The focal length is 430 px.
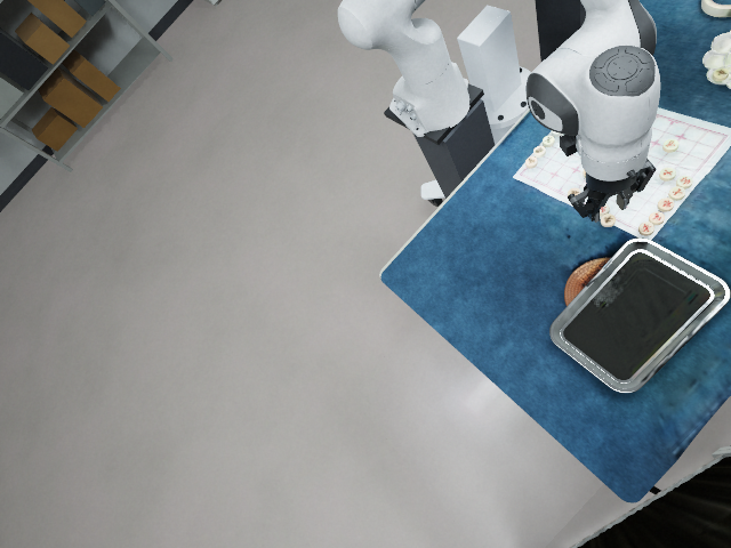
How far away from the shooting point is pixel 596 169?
629mm

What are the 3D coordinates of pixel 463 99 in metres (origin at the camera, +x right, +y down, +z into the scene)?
(0.235, -0.418, 1.034)

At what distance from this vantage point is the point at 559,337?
0.774 meters

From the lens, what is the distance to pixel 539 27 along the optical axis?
1.255 meters

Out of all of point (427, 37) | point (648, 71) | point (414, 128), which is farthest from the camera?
point (414, 128)

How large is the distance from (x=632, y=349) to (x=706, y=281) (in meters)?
0.164

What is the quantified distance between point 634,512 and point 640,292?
74.4 centimetres

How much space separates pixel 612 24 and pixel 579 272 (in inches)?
16.16

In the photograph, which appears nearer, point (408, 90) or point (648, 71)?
point (648, 71)

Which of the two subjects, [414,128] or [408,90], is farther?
[414,128]

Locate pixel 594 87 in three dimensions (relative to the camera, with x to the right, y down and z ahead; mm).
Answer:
(275, -224, 517)

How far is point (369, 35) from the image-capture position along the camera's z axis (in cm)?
79.5

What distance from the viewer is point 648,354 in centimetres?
71.1

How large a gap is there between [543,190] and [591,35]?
1.187ft

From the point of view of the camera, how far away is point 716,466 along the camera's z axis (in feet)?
3.470

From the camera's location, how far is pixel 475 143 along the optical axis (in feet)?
3.759

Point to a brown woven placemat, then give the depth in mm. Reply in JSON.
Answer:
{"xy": [594, 267], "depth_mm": 798}

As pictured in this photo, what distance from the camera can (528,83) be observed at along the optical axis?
619mm
